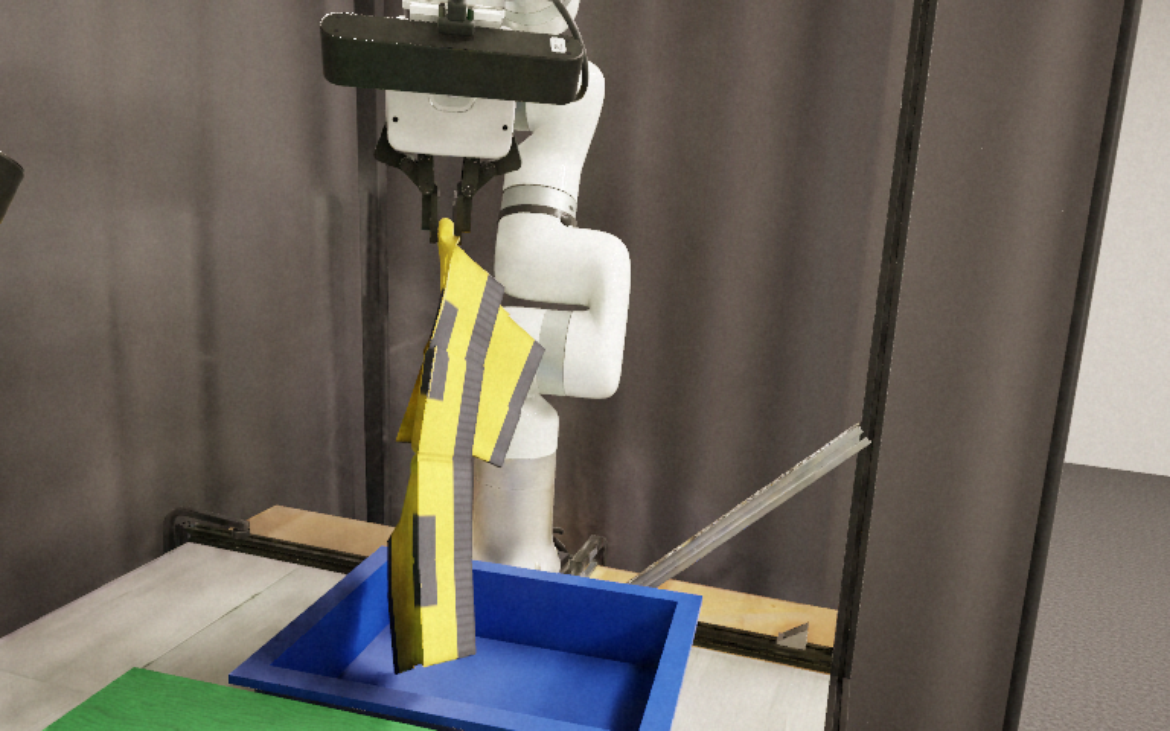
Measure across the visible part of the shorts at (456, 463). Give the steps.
Actual span ≈ 30.9 cm
Opposite edges: (417, 665), (493, 278)
Span in pixels = √((493 − 417)² + (665 − 278)²) = 394 px
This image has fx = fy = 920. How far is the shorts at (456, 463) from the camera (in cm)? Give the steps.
Depth = focal length × actual span ÷ span in pixels = 920 × 30.9 ÷ 394 = 72.2 cm
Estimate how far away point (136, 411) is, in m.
1.117
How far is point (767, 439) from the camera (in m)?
1.466
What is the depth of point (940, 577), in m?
1.467
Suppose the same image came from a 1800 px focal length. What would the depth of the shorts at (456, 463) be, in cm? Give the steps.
Depth = focal length × actual span ÷ span in pixels = 1800 × 30.9 ÷ 394 = 141.2 cm
